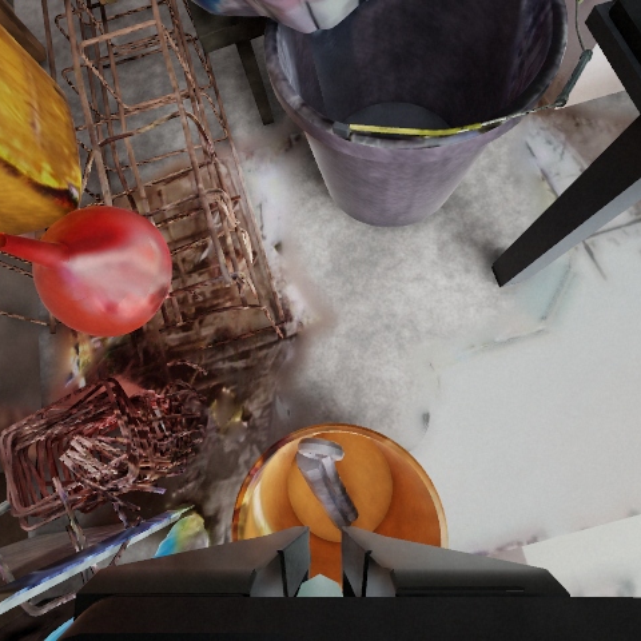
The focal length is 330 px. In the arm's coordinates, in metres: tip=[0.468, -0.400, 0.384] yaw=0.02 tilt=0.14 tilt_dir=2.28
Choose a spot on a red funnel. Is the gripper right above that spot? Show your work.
Red funnel: pixel (90, 246)
Spot straight below the gripper: (351, 430)
Gap right in the image ≈ -0.248 m
Gap up in the image ≈ 0.194 m
Image right, in the arm's axes = (cos(yaw), sin(yaw)) = (cos(0.02), sin(0.02)) = (1.000, 0.020)
Image up, in the arm's axes = (-sin(yaw), cos(yaw)) = (-0.020, 1.000)
Move = gap right × image right + gap up × image up = -0.248 × (1.000, 0.020) + 0.194 × (-0.020, 1.000) = (-0.252, 0.189) m
New position = tip + move = (0.468, -0.400) + (-0.252, 0.189) = (0.216, -0.211) m
Length of the move = √((-0.252)² + 0.189²) = 0.315 m
Lined up (within 0.02 m)? 0.315 ≥ 0.02, so no
